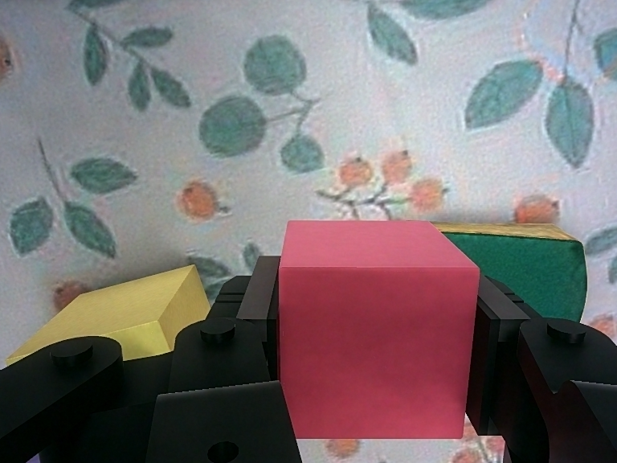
Distance of the pink cube located at (365, 338) from the lens in mm? Just the number.
81

So how far away from us is the spot at (29, 201) in this picture in mm? Just the number.
249

Using depth, how far is the spot at (29, 201) from the pink cube located at (365, 338) in mm? Just the number.
236

What distance is the spot at (228, 194) from the camera at in mm? Just the number.
248

From where this photo was taken, how far away is the spot at (186, 296) in mm? Just the number.
233

I need to know which of the spot at (424, 381) and the spot at (328, 79) is farther from the camera.
spot at (328, 79)

The spot at (125, 44) — depth in mm? Just the number.
228

